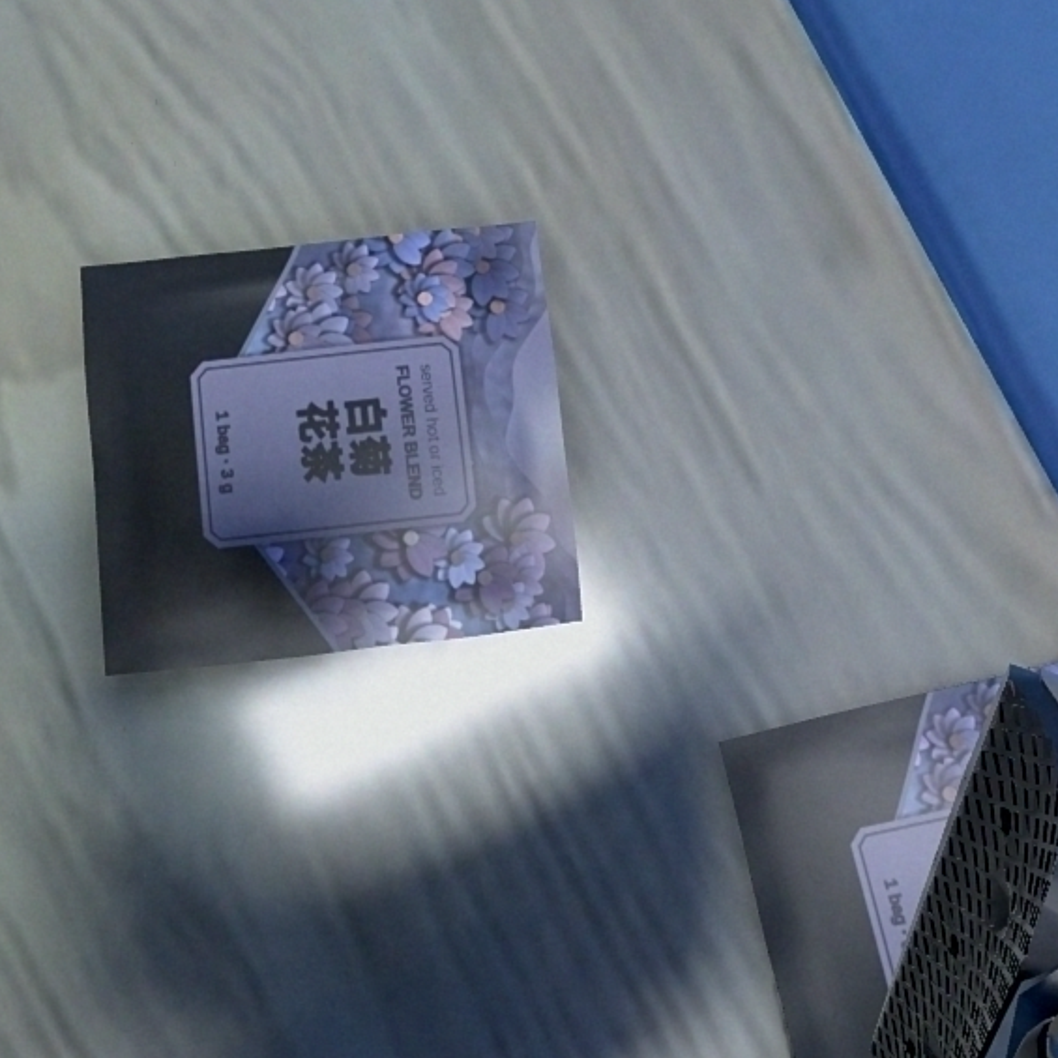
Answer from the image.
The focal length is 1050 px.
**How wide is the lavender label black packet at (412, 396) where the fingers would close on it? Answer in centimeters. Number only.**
8.9

